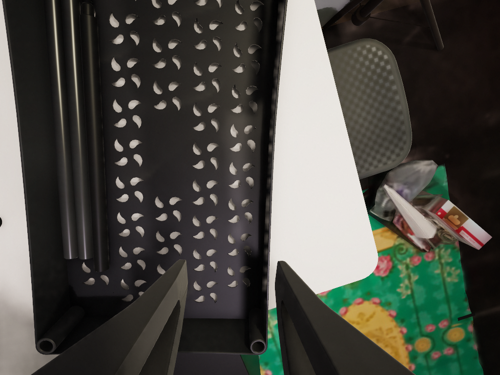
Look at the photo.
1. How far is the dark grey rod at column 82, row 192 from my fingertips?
roughly 18.6 cm
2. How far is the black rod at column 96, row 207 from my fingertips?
roughly 17.8 cm
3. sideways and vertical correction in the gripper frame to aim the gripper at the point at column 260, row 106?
right: 2.2 cm / up: 3.7 cm
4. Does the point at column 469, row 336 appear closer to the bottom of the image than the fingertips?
yes
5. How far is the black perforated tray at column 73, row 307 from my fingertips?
roughly 23.7 cm
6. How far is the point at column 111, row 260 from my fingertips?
roughly 19.6 cm
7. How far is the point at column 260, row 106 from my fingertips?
roughly 16.7 cm
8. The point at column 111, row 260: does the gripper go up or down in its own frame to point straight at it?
down
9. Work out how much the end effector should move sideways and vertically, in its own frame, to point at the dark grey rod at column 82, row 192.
left: 13.3 cm / down: 2.8 cm
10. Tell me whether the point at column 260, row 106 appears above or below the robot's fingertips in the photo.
above
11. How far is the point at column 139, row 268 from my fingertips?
roughly 18.5 cm
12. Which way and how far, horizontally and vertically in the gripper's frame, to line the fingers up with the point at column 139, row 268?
left: 9.6 cm / down: 10.6 cm
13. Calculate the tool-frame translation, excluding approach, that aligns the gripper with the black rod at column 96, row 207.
left: 12.2 cm / down: 4.1 cm
